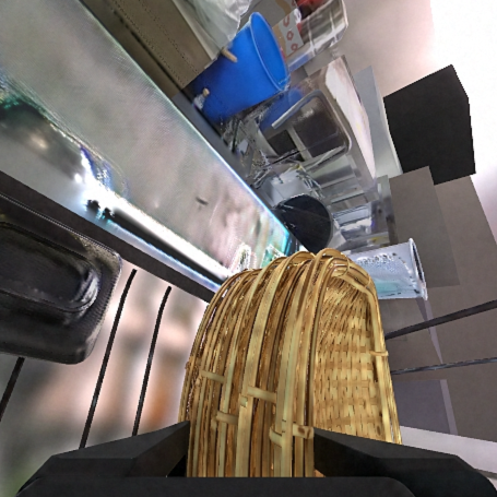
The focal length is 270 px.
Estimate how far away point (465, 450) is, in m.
0.72
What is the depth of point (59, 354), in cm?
13.6
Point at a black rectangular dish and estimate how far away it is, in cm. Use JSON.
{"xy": [11, 295], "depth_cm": 11.1}
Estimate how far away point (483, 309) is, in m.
0.24
